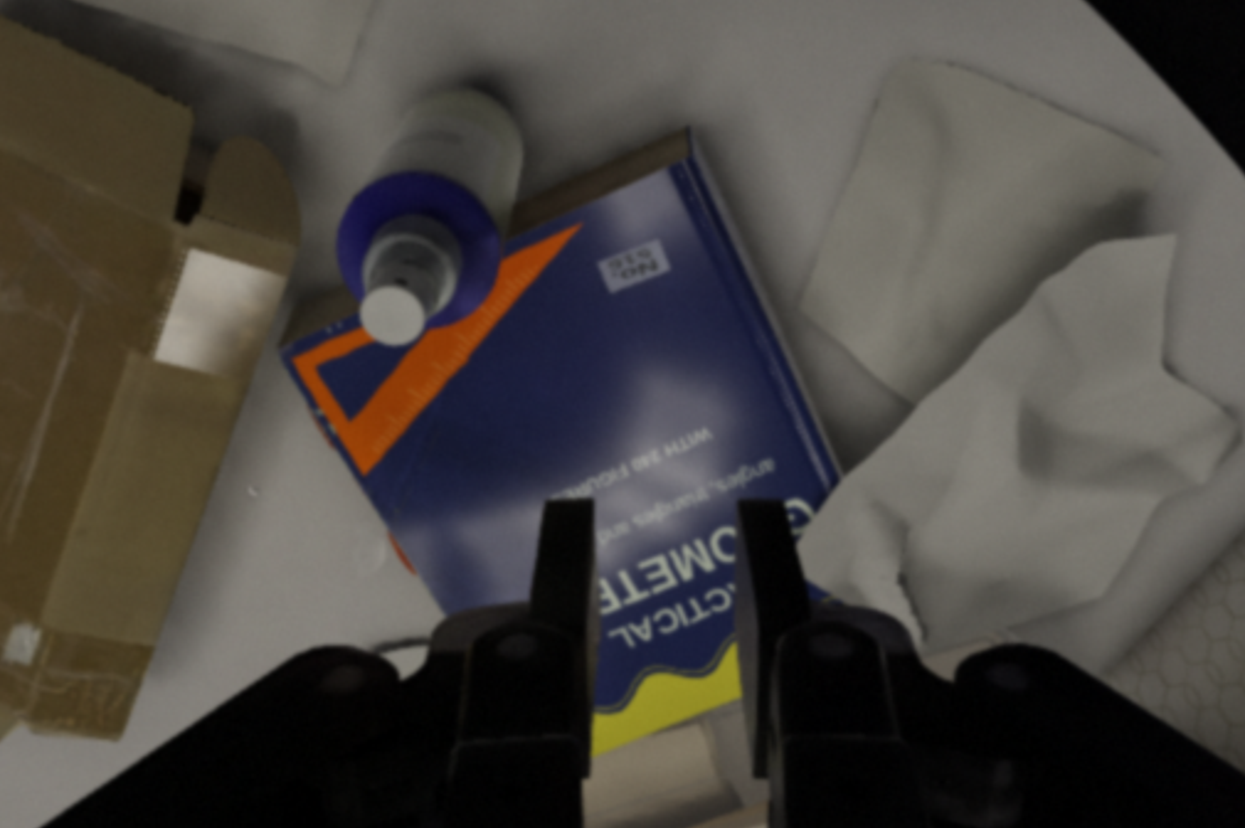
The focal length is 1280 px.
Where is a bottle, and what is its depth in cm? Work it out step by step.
Position in the image: (432, 247)
Opposite edges: (367, 175), (500, 260)
Size in the image = sqrt((500 - 367)**2 + (260 - 175)**2) = 158 px
Real size ~ 4.9 cm
Depth = focal length * real size / size in the image = 1280 * 4.9 / 158 = 39.7 cm
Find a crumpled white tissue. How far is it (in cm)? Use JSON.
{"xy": [1009, 511], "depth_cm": 57.1}
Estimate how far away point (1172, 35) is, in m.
1.211
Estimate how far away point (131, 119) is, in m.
0.458
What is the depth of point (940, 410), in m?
0.524
